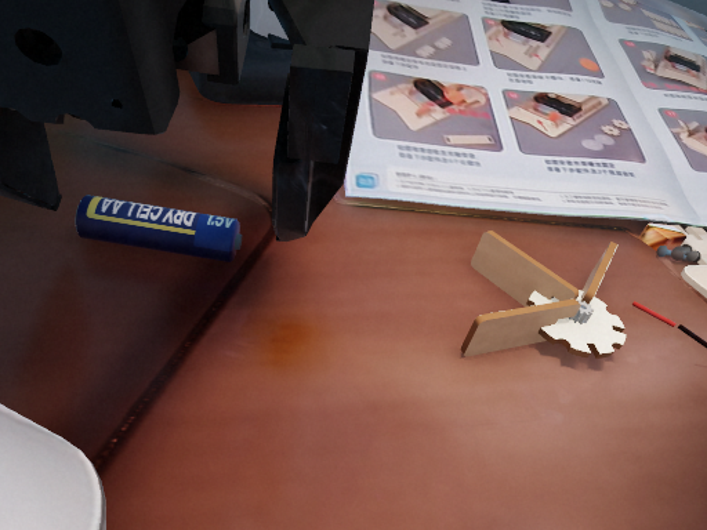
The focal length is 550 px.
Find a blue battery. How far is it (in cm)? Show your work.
Location: (206, 235)
Opposite edges: (76, 215), (241, 242)
Size in the image = sqrt((241 - 76)^2 + (242 - 215)^2) = 167 px
Actual size: about 5.1 cm
Distance from the camera = focal length * actual size / size in the image = 550 * 5.1 / 167 = 16.8 cm
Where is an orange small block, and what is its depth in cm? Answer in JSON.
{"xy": [673, 236], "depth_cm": 20.5}
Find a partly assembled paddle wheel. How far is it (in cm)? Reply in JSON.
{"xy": [558, 307], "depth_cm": 15.5}
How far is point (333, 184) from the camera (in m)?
0.128
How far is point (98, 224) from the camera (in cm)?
16.7
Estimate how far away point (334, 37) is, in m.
0.094
